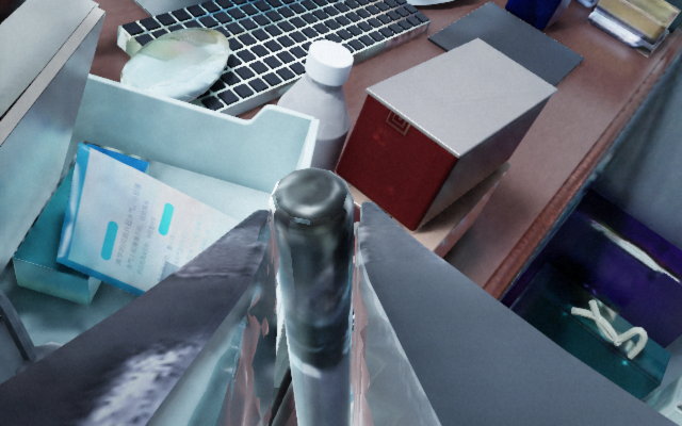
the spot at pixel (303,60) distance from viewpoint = 677 mm.
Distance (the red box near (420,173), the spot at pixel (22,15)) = 255 mm.
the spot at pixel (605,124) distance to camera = 811 mm.
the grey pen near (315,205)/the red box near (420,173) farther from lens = The red box.
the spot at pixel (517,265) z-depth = 590 mm.
